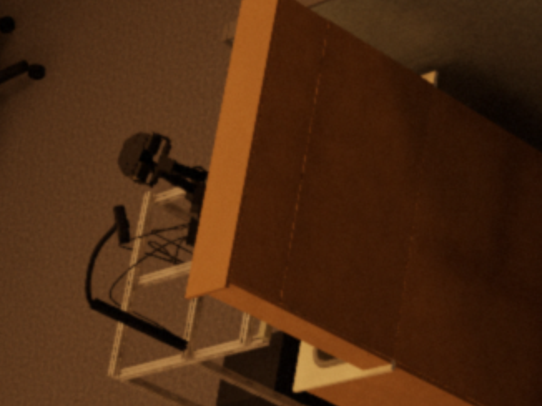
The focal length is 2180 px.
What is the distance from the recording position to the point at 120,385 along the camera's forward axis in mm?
6030

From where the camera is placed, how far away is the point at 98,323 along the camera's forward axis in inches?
245.57

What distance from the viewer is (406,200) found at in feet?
14.160

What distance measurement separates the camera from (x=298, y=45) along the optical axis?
13.801 ft

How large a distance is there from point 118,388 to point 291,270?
2.056 meters

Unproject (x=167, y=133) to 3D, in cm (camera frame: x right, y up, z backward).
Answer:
(-30.3, 20.1, -637.0)

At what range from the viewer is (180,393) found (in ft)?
19.036

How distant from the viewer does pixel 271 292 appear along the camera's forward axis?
4021 millimetres

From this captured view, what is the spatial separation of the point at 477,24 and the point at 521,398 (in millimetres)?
764

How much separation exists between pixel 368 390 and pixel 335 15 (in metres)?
0.774

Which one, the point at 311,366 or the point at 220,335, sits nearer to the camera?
the point at 311,366

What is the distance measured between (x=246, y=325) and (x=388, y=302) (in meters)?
0.468

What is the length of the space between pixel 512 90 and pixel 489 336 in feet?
1.892

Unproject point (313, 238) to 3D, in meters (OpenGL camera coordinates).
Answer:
(0.080, -0.068, -4.119)

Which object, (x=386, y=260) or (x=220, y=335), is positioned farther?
(x=220, y=335)

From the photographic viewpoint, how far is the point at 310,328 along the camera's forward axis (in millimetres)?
4094

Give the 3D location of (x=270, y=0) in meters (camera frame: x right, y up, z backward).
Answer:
(-0.002, 0.389, -4.213)

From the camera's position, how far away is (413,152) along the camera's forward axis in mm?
4359

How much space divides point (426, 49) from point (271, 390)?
0.867 meters

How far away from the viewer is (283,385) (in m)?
4.944
